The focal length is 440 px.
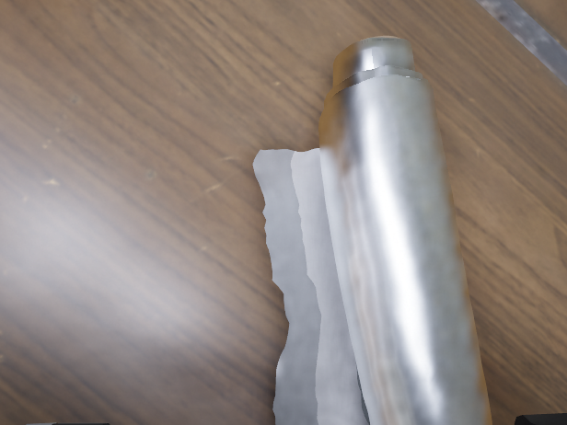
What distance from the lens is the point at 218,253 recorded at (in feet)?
0.658

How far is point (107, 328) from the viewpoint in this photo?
189 mm

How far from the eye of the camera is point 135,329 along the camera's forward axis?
0.190 m

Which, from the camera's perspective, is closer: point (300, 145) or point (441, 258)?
point (441, 258)

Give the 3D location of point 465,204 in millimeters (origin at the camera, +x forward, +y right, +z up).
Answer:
(223, 93, 4)

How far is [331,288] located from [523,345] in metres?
0.105

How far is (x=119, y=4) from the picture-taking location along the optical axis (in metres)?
0.212

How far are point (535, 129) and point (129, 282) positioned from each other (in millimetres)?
221

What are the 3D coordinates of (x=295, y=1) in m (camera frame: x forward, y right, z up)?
(0.226, 0.006, 0.105)

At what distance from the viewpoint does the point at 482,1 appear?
24.4cm

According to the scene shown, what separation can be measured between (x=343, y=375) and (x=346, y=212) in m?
0.076

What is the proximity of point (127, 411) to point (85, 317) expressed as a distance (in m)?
0.043

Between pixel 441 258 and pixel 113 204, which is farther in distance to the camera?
pixel 113 204

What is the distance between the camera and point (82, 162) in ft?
0.651

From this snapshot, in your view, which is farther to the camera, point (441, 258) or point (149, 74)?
point (149, 74)

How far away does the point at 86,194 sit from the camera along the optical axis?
19.7cm

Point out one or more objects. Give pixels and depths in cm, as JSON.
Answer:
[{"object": "silver aluminum foil roll", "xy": [393, 228], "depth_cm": 16.2}]

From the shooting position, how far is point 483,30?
24.1cm
